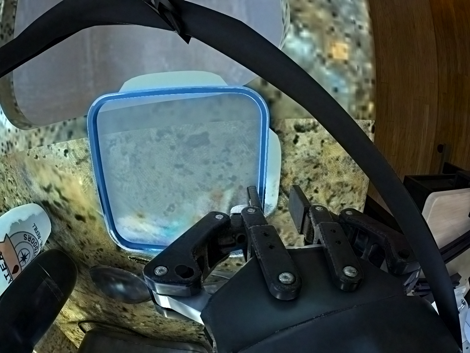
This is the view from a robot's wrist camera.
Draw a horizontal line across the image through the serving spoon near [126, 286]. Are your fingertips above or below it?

The fingertips appear above the serving spoon near [126, 286] in the image.

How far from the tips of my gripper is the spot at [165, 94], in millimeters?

I'd put it at 124 millimeters.

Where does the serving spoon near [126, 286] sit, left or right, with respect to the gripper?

The serving spoon near [126, 286]? left.

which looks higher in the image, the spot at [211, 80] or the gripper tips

The spot at [211, 80] is higher in the image.

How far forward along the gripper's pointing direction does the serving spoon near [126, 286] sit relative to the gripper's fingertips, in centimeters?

Estimated 3.4 centimeters.

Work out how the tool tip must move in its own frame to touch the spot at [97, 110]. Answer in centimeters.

Using the gripper's own axes, the move from the fingertips to the spot at [97, 110] is 16.1 centimeters to the left, 7.1 centimeters up and 3.7 centimeters forward.

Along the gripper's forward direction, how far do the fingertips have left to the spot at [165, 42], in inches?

Approx. 11.1 inches.

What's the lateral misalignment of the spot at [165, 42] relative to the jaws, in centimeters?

16.4 centimeters to the left to line up with the spot at [165, 42].

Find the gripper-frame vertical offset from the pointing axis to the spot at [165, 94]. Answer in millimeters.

The gripper's vertical error to the spot at [165, 94], expressed in its own frame, is 78 millimeters up.

